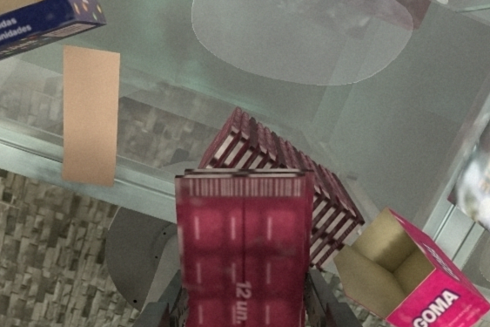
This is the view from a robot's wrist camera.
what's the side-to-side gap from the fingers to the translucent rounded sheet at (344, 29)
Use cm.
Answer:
7.7 cm to the right
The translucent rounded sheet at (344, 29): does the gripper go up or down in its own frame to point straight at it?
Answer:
up
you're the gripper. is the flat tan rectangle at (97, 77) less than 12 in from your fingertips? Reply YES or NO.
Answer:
YES
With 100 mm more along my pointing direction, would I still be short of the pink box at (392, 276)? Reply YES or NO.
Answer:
YES
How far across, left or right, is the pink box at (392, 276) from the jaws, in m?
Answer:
0.143 m to the right
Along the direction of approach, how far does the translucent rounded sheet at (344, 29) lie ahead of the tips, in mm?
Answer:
156 mm
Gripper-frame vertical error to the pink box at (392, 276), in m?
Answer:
0.083 m down
